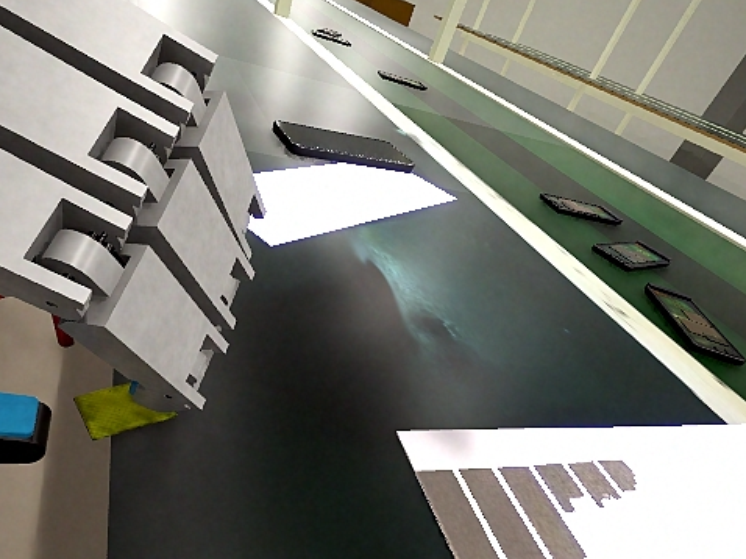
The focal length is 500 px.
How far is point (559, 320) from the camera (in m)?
0.415
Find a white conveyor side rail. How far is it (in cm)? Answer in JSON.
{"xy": [564, 264], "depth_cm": 52.0}
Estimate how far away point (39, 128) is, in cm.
12.3
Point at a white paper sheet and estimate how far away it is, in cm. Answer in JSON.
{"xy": [351, 191], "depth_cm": 51.1}
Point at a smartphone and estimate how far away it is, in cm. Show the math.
Position in the image: (351, 150)
Endpoints: (276, 135), (411, 161)
Apparent span = √((411 − 276)² + (161 − 135)²) = 137 px
True span ≈ 16.8 cm
Distance = focal length × true span ÷ apparent span = 500 × 16.8 ÷ 137 = 61.3 cm
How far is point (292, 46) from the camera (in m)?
1.138
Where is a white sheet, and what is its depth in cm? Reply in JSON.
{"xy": [568, 537], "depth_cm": 23.4}
